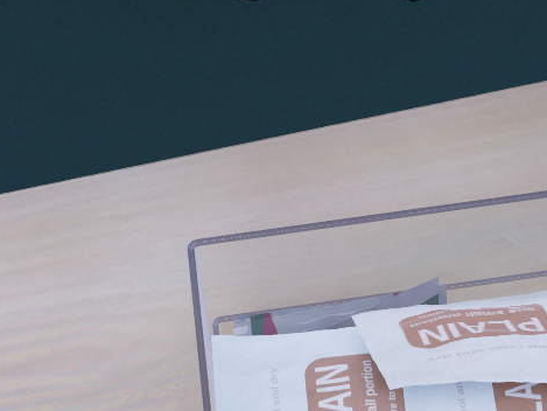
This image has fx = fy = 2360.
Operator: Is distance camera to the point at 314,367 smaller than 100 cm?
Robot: Yes
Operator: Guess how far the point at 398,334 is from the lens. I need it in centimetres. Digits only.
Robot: 68.9
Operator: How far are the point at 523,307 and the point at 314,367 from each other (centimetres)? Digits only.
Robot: 6.4
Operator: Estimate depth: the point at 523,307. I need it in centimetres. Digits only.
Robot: 69.6
